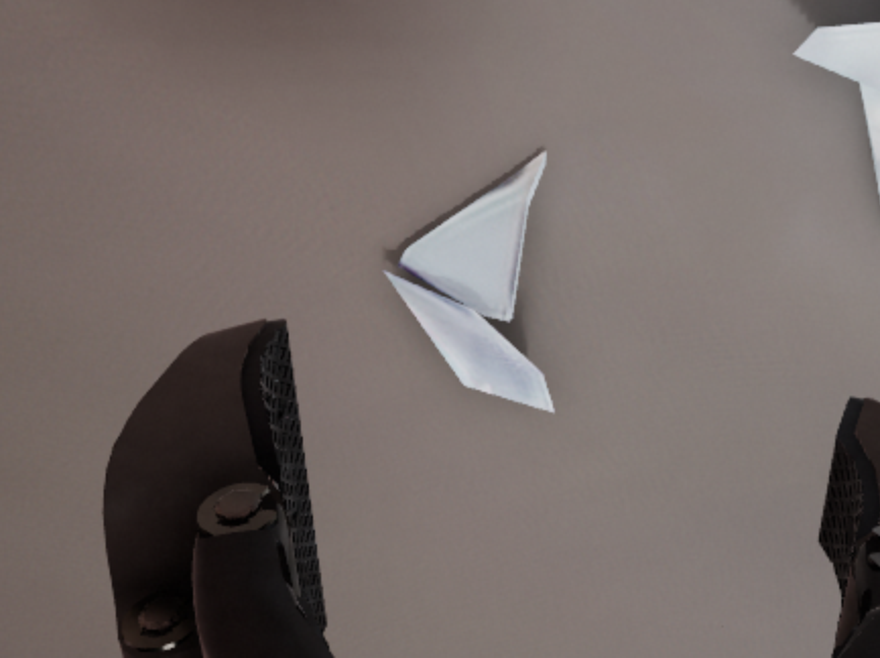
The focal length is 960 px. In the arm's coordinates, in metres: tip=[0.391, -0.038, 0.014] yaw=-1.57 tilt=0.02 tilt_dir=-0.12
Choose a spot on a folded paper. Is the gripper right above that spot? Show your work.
Folded paper: at (456, 254)
Where the gripper would land: (558, 184)
Error right in the picture ~ -0.029 m
Error up in the picture ~ -0.019 m
Picture right, in the arm's axes = (cos(yaw), sin(yaw)) = (cos(-1.57), sin(-1.57)) = (0.001, -1.000)
Picture up, in the arm's axes = (-sin(yaw), cos(yaw)) = (1.000, 0.001)
Move = error right * picture right + error up * picture up = -0.029 * (0.001, -1.000) + (-0.019) * (1.000, 0.001) = (-0.019, 0.029) m
New position = tip + move = (0.391, -0.038) + (-0.019, 0.029) = (0.372, -0.009) m
Distance to move = sqrt((-0.019)**2 + 0.029**2) = 0.035 m
Lined up (within 0.02 m)? 0.035 >= 0.02, so no
